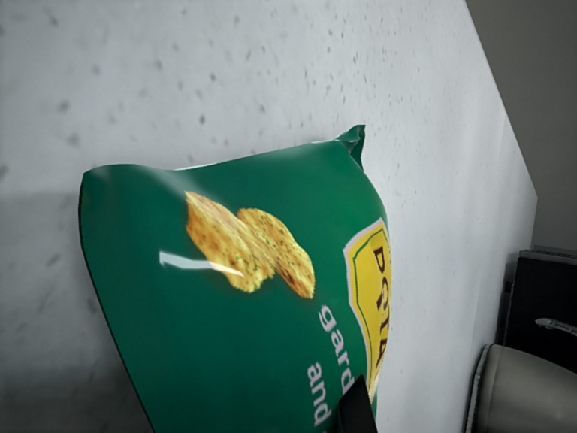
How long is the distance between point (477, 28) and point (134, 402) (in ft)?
6.067

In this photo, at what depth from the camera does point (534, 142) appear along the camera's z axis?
1588mm

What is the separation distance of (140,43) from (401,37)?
0.607 ft

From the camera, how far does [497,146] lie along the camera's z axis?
0.630m

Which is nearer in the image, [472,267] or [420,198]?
[420,198]

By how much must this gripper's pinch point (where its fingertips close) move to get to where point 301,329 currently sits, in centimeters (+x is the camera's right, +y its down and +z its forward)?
(0.4, -2.4, -2.3)

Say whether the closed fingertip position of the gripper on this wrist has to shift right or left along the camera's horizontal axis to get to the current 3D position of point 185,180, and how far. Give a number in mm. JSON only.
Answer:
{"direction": "left", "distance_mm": 19}

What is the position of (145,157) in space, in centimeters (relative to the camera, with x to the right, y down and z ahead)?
(-3.3, -1.4, 11.7)

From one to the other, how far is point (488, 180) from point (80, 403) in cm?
57.5

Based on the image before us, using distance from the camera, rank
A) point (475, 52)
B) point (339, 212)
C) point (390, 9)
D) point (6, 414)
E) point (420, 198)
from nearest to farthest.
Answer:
point (6, 414)
point (339, 212)
point (390, 9)
point (420, 198)
point (475, 52)

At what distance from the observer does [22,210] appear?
92mm

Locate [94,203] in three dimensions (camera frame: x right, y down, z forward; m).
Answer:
(-0.027, -0.002, 0.069)

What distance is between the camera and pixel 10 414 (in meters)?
0.095

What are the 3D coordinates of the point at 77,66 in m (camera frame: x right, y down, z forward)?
(-0.041, -0.029, 0.098)

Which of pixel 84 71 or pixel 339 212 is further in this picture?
pixel 339 212

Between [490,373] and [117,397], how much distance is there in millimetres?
693

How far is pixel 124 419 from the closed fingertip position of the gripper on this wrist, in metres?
0.039

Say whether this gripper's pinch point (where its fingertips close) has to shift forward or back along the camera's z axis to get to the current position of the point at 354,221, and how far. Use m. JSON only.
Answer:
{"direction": "forward", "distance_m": 0.019}

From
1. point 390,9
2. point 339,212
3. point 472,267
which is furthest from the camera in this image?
point 472,267

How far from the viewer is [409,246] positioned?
32.7 cm

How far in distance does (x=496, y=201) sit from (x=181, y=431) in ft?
2.239

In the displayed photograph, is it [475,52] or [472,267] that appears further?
[472,267]

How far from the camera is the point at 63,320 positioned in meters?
0.103

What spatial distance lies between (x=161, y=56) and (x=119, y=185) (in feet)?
0.171

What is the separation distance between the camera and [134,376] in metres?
0.071

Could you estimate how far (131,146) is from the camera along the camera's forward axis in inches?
4.44

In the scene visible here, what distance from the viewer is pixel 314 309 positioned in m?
0.104
